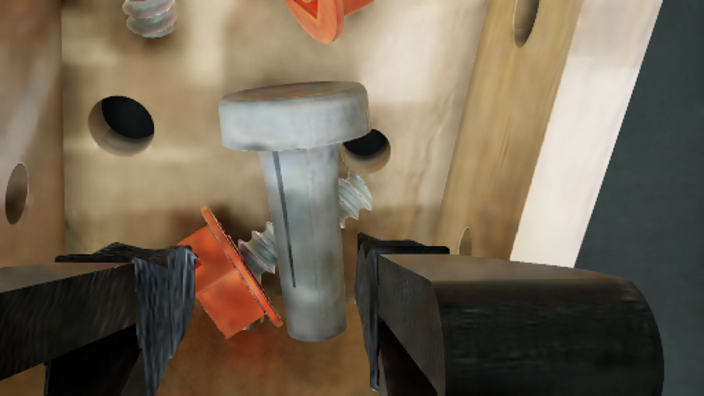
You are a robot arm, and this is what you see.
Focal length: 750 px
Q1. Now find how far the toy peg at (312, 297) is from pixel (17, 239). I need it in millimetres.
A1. 63

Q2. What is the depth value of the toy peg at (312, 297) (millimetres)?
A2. 165

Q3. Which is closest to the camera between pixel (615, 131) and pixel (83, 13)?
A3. pixel (615, 131)

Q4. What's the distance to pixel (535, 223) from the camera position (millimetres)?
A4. 126

